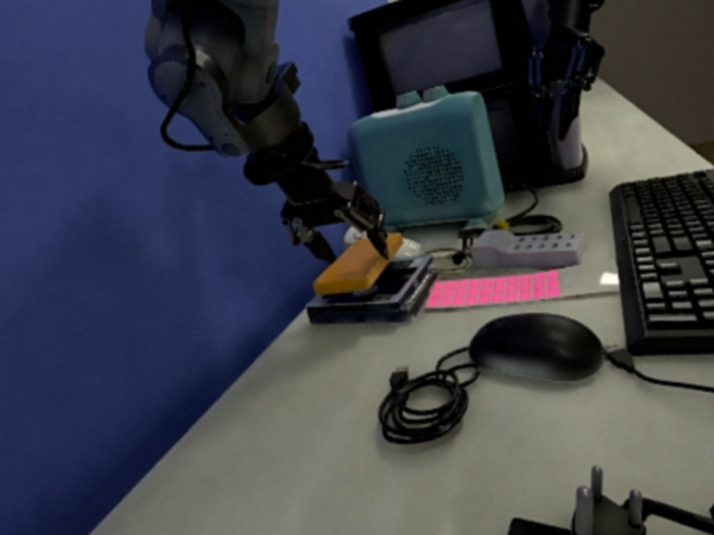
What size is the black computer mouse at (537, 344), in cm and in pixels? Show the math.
Physical size: about 10.8 cm
Edges: (475, 333), (604, 357)
Size in pixels = sqrt((604 - 475)^2 + (357 - 333)^2) = 131 px
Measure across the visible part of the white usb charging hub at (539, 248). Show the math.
Physical size: about 14.2 cm
Edges: (470, 250), (585, 247)
Size in pixels = sqrt((585 - 470)^2 + (250 - 247)^2) = 115 px
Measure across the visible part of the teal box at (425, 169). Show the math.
Physical size: about 22.4 cm
Edges: (409, 92), (437, 223)
Size in pixels = sqrt((437 - 409)^2 + (223 - 92)^2) = 134 px
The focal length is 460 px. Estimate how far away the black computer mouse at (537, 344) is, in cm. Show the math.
Distance = focal length * physical size / size in pixels = 460 * 10.8 / 131 = 37.9 cm
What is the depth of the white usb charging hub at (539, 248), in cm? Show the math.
Distance = focal length * physical size / size in pixels = 460 * 14.2 / 115 = 56.8 cm
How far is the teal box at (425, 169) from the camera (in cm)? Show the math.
Distance = focal length * physical size / size in pixels = 460 * 22.4 / 134 = 76.9 cm
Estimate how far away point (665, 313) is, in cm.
38.5
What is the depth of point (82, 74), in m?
0.406
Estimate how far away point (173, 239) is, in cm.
46.9
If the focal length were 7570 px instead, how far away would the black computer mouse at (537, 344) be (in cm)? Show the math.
Distance = focal length * physical size / size in pixels = 7570 * 10.8 / 131 = 624.1 cm
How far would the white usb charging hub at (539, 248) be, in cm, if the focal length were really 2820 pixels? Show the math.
Distance = focal length * physical size / size in pixels = 2820 * 14.2 / 115 = 348.2 cm
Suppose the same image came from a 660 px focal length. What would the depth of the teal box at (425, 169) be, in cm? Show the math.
Distance = focal length * physical size / size in pixels = 660 * 22.4 / 134 = 110.3 cm
